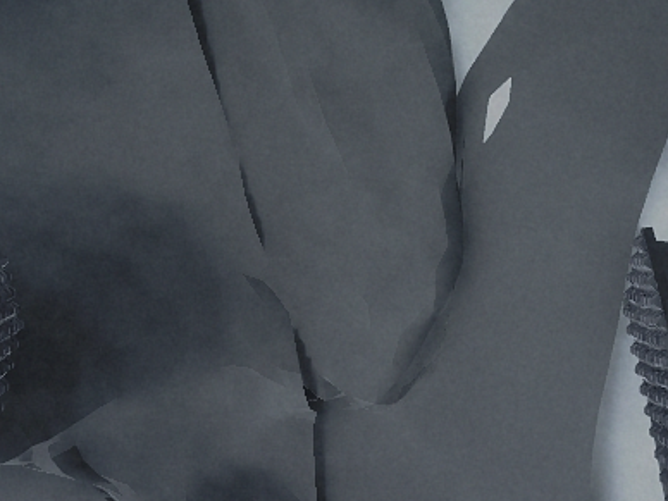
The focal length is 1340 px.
Compute the depth of the spot at (661, 150) in camera coordinates. Roughly is fine.
Approximately 6 in

Compute the depth of the spot at (648, 145) in camera coordinates. Roughly is fine.
Approximately 6 in

Compute the depth of the spot at (455, 395) in camera coordinates. Roughly is fine.
Approximately 7 in

Compute the depth of the spot at (438, 391) in camera coordinates. Roughly is fine.
Approximately 7 in

Compute the depth of the spot at (160, 200) in camera coordinates. Roughly is fine.
Approximately 7 in

